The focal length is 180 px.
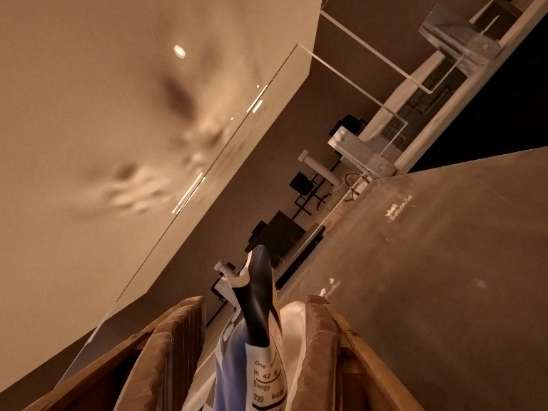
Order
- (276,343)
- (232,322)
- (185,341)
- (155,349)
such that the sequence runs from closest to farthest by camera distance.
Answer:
(155,349)
(185,341)
(276,343)
(232,322)

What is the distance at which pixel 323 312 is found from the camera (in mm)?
82

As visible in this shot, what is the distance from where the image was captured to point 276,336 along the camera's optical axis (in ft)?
0.427

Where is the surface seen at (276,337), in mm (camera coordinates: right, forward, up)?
(2, 129, -95)

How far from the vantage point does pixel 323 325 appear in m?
0.072

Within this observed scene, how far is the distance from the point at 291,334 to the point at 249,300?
172 millimetres

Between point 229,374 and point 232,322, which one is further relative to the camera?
point 232,322

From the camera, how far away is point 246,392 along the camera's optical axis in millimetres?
109

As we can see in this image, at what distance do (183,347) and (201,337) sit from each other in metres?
0.027

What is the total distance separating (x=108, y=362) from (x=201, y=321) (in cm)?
4.9

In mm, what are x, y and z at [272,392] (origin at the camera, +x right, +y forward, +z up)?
(-1, 105, -109)

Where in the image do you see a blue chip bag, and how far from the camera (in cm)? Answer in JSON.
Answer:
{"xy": [242, 340], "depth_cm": 10.9}

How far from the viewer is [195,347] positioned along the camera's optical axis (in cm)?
9.0

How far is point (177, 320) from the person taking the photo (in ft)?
0.248

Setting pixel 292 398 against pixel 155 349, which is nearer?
pixel 155 349

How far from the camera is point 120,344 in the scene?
0.209ft

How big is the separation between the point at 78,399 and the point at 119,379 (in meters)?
0.012

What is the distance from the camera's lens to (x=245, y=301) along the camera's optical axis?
0.104 meters
